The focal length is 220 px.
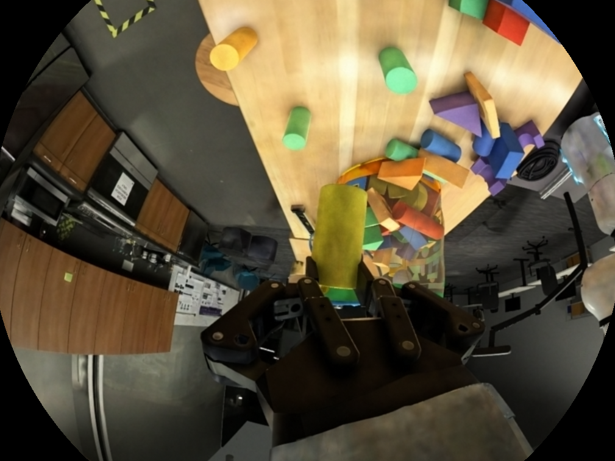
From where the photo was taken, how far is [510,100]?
7.82 inches

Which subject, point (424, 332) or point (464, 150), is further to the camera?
point (464, 150)

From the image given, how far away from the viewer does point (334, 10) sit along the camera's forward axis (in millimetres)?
166

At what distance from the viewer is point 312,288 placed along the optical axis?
0.113 m

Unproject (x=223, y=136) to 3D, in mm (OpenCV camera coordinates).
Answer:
(-744, -843, 1724)

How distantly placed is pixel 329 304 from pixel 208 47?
2.582ft

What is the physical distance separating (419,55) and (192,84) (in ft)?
5.398

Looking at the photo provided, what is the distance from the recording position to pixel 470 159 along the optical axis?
0.354 metres

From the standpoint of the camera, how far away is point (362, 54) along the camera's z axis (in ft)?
0.729

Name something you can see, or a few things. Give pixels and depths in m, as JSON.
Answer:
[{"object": "orange block", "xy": [409, 168], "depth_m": 0.339}, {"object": "orange cylinder", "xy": [244, 35], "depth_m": 0.185}, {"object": "blue cylindrical block", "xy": [432, 145], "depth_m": 0.309}, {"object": "green cylindrical block", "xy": [405, 83], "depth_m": 0.192}, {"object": "yellow block", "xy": [336, 218], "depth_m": 0.150}, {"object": "purple block", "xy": [455, 110], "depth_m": 0.233}]

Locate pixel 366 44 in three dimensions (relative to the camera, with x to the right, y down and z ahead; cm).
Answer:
(7.8, -24.6, 20.6)

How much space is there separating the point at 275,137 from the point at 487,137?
397 millimetres

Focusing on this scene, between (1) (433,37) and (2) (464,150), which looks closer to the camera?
(1) (433,37)

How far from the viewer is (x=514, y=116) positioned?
219mm

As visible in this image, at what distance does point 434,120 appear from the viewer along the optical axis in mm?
297

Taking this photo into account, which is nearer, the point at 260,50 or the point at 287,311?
the point at 287,311

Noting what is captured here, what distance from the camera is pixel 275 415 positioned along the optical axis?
0.151 ft

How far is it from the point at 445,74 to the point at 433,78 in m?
0.020
